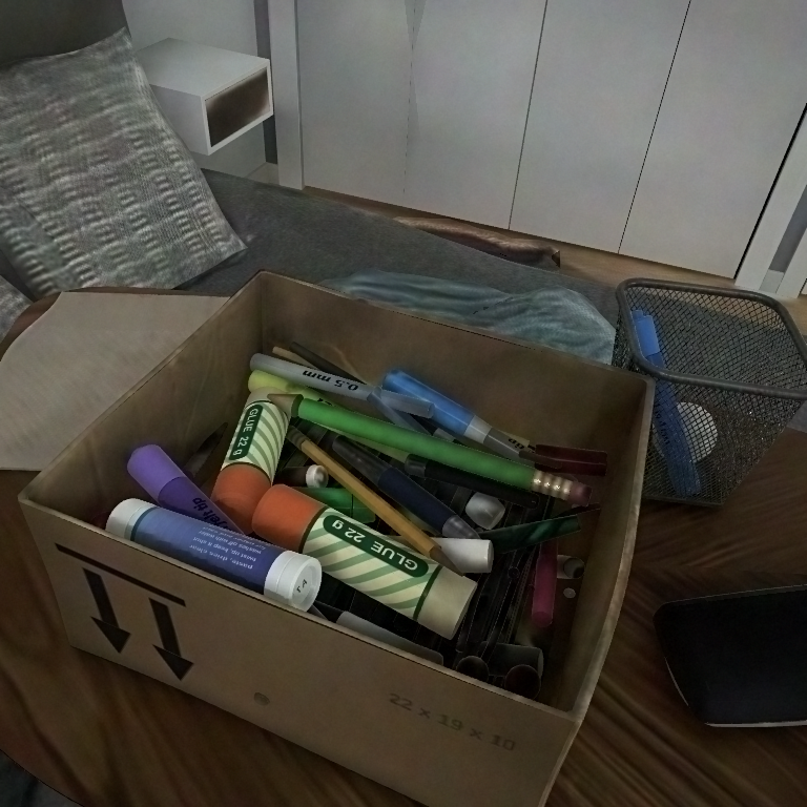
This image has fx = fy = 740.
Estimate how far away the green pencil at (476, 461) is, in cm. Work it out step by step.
True size ≈ 18.0 cm
Opposite edges: (266, 396), (590, 497)
Size in pixels = √((590 - 266)² + (497 - 396)²) = 339 px
Depth = focal length × true size / size in pixels = 740 × 18.0 / 339 = 39.3 cm
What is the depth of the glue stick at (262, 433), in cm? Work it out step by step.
True size ≈ 2.5 cm
Opposite edges: (237, 426), (283, 440)
Size in pixels = √((283 - 237)² + (440 - 426)²) = 48 px
Depth = focal length × true size / size in pixels = 740 × 2.5 / 48 = 38.5 cm
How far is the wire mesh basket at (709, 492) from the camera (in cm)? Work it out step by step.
True size ≈ 13.3 cm
Opposite edges: (701, 505), (714, 285)
Size in pixels = √((714 - 701)² + (505 - 285)²) = 220 px
Depth = focal length × true size / size in pixels = 740 × 13.3 / 220 = 44.7 cm
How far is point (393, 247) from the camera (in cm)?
155.4
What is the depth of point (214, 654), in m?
0.308
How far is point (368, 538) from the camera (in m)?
0.321
